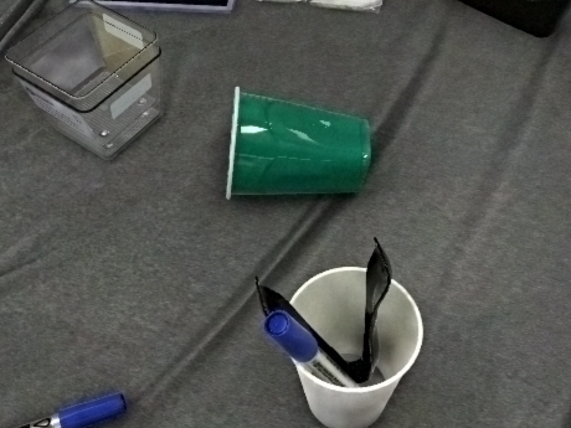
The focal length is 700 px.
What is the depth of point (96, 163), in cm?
67.7
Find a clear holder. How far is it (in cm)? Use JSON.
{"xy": [111, 122], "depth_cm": 63.8}
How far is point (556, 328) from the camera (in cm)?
56.4
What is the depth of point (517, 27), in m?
0.766
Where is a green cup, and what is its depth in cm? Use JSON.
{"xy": [301, 158], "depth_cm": 58.9}
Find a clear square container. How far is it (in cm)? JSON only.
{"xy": [91, 44], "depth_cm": 69.3}
